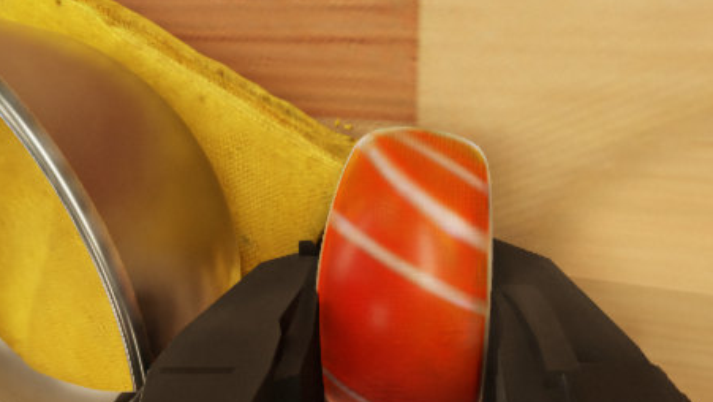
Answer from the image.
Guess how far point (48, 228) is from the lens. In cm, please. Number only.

14.0

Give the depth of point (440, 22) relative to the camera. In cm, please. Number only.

10.3

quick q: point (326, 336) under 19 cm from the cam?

yes

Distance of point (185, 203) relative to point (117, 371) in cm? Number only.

7.0

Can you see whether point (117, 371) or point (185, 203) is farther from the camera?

point (117, 371)

